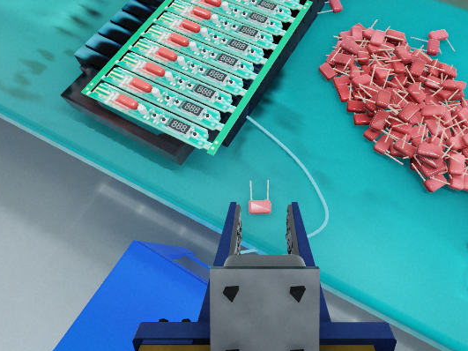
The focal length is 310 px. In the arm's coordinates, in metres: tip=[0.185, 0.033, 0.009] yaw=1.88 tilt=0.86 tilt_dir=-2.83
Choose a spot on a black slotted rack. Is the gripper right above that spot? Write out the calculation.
Black slotted rack: pixel (118, 26)
Spot straight below the gripper: (264, 233)
Offset right in the picture ≈ -0.122 m
Offset up in the picture ≈ 0.169 m
Picture right, in the arm's axes = (cos(yaw), sin(yaw)) = (cos(1.88), sin(1.88)) = (-0.304, 0.953)
Picture up, in the arm's axes = (-sin(yaw), cos(yaw)) = (-0.953, -0.304)
Move = offset right × picture right + offset up × picture up = -0.122 × (-0.304, 0.953) + 0.169 × (-0.953, -0.304) = (-0.124, -0.168) m
Goal = tip + move = (0.185, 0.033) + (-0.124, -0.168) = (0.061, -0.135) m
Distance to move = √((-0.124)² + (-0.168)²) = 0.209 m
Lined up (within 0.02 m)? 0.209 ≥ 0.02, so no
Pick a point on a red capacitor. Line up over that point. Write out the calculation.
Red capacitor: pixel (266, 205)
Spot straight below the gripper: (264, 233)
Offset right in the picture ≈ 0.002 m
Offset up in the picture ≈ 0.019 m
Picture right, in the arm's axes = (cos(yaw), sin(yaw)) = (cos(1.88), sin(1.88)) = (-0.304, 0.953)
Picture up, in the arm's axes = (-sin(yaw), cos(yaw)) = (-0.953, -0.304)
Move = offset right × picture right + offset up × picture up = 0.002 × (-0.304, 0.953) + 0.019 × (-0.953, -0.304) = (-0.019, -0.004) m
Goal = tip + move = (0.185, 0.033) + (-0.019, -0.004) = (0.166, 0.029) m
Distance to move = √((-0.019)² + (-0.004)²) = 0.019 m
Lined up before the move (within 0.02 m)? 0.019 < 0.02, so yes
